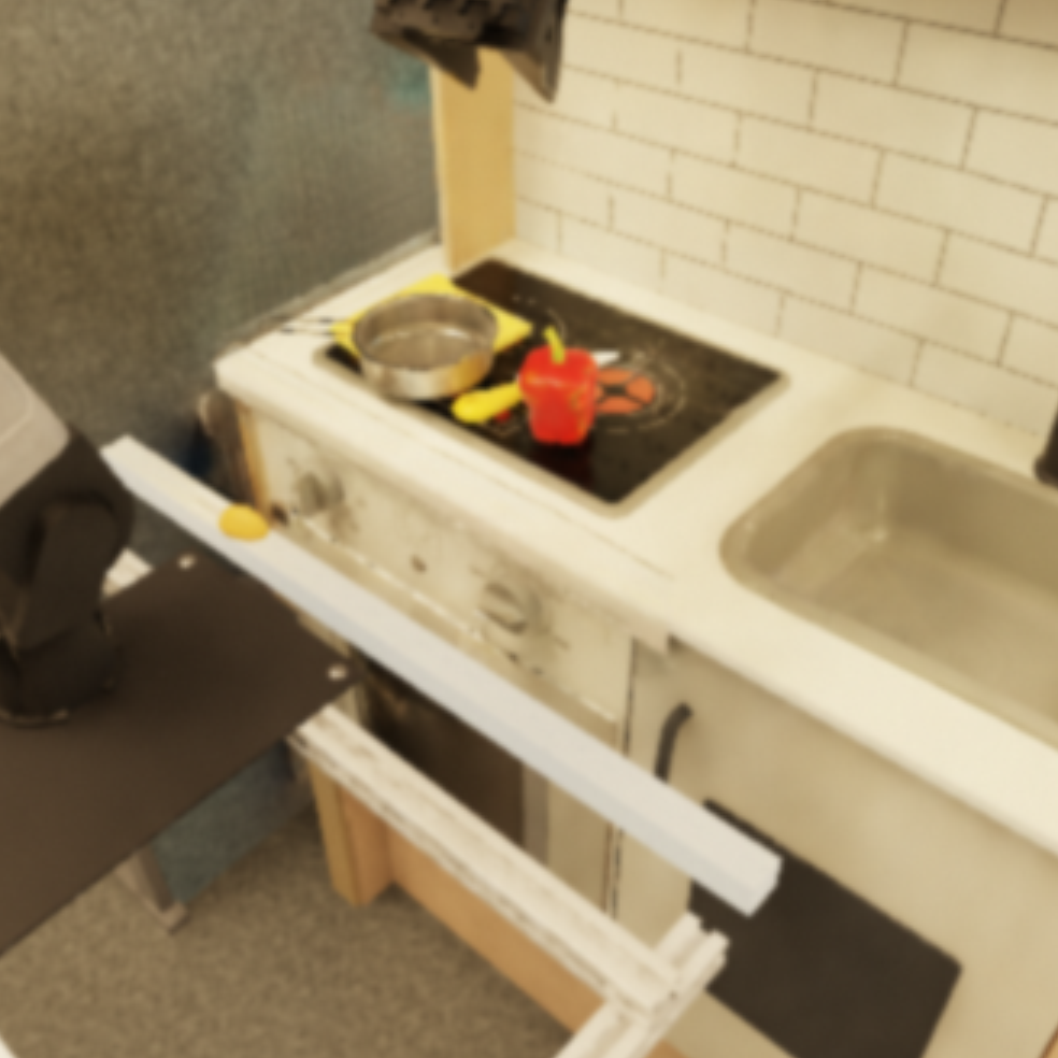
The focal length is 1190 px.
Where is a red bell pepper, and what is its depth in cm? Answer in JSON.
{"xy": [566, 379], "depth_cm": 71.3}
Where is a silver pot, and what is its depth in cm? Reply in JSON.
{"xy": [414, 346], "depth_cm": 83.5}
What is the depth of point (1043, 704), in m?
0.659
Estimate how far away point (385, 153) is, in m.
1.090
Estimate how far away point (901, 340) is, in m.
0.766
